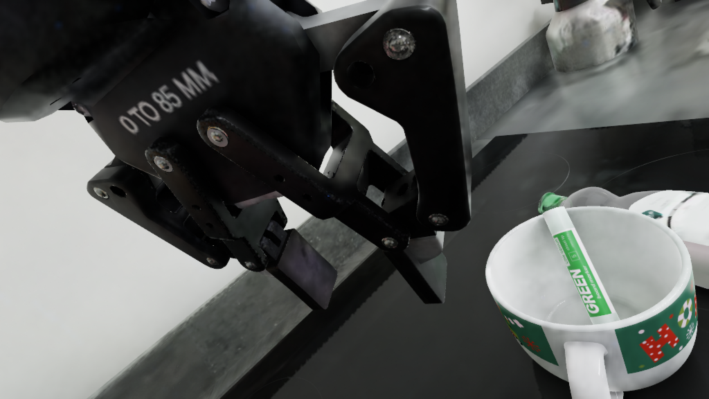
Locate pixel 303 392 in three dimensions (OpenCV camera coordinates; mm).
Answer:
(-58, 218, 382)

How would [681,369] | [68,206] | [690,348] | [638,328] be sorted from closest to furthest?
[638,328], [690,348], [681,369], [68,206]

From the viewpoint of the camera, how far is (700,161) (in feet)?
1.214

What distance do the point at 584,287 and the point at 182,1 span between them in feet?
0.965

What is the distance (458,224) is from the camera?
3.58 inches

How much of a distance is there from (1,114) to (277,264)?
95mm

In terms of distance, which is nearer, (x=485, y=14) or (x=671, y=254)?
(x=671, y=254)

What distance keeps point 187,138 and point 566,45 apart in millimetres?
890

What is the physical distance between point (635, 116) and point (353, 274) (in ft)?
1.610

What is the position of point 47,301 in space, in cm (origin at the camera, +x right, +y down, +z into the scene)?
(-36.6, 12.2, 40.2)

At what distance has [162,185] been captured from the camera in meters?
0.138

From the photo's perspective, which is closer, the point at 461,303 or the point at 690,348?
the point at 690,348

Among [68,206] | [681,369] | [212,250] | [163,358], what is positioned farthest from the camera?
[163,358]

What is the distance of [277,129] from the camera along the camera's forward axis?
86mm

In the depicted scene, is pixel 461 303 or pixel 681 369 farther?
pixel 461 303

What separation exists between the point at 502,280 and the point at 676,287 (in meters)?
0.114

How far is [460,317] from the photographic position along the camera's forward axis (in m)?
0.359

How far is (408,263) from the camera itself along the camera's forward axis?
0.115 meters

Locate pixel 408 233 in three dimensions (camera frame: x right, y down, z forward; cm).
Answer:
(1.6, 1.0, 10.4)

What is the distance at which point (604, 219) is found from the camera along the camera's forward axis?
26.7 centimetres

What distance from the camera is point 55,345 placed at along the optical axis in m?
0.409

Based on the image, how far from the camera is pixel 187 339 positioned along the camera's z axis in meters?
0.461

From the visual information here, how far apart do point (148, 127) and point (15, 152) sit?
1.403 feet
